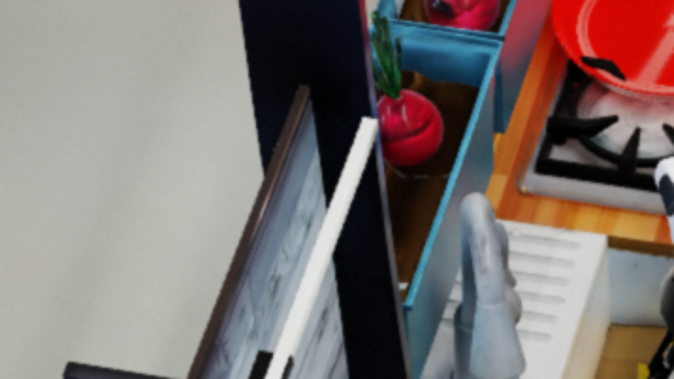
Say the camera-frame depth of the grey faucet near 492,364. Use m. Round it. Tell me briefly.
Maybe 3.4 m.
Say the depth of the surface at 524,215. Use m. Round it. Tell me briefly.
Maybe 3.7 m.
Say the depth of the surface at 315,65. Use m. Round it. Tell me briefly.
Maybe 3.2 m.
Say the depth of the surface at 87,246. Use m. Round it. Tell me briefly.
Maybe 4.5 m.
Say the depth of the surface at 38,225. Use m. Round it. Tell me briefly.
Maybe 4.6 m.
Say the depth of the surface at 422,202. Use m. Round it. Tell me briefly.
Maybe 3.6 m.
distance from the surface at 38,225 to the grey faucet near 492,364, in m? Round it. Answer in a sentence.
My estimate is 1.2 m.
